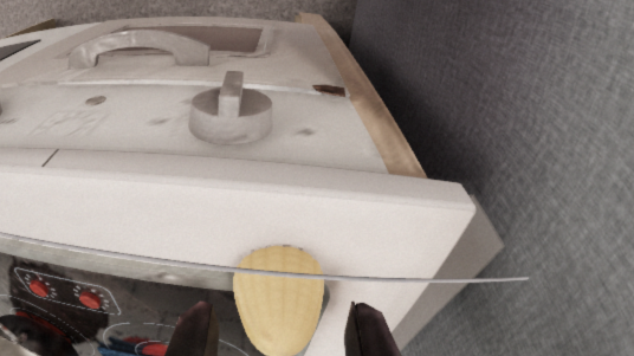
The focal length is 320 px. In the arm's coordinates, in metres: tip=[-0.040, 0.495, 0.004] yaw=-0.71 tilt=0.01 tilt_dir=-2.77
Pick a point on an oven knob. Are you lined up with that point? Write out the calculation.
Oven knob: pixel (252, 122)
Spot straight below the gripper: (282, 281)
Offset right in the picture ≈ -0.014 m
Offset up in the picture ≈ 0.047 m
Picture right, in the arm's axes = (cos(yaw), sin(yaw)) = (cos(-0.71), sin(-0.71)) = (0.758, -0.652)
Picture up, in the arm's axes = (-sin(yaw), cos(yaw)) = (0.652, 0.758)
Move = offset right × picture right + offset up × picture up = -0.014 × (0.758, -0.652) + 0.047 × (0.652, 0.758) = (0.020, 0.045) m
Target = tip + move = (-0.040, 0.495) + (0.020, 0.045) = (-0.020, 0.540) m
Length of the move = √(0.020² + 0.045²) = 0.049 m
Lined up (within 0.02 m)? 0.049 ≥ 0.02, so no
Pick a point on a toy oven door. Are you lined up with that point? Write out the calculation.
Toy oven door: pixel (304, 66)
Spot straight below the gripper: (282, 281)
Offset right in the picture ≈ 0.017 m
Offset up in the picture ≈ 0.037 m
Picture right, in the arm's axes = (cos(yaw), sin(yaw)) = (cos(-0.71), sin(-0.71)) = (0.758, -0.652)
Picture up, in the arm's axes = (-sin(yaw), cos(yaw)) = (0.652, 0.758)
Move = offset right × picture right + offset up × picture up = 0.017 × (0.758, -0.652) + 0.037 × (0.652, 0.758) = (0.037, 0.017) m
Target = tip + move = (-0.040, 0.495) + (0.037, 0.017) = (-0.003, 0.512) m
Length of the move = √(0.037² + 0.017²) = 0.041 m
Lined up (within 0.02 m)? 0.041 ≥ 0.02, so no
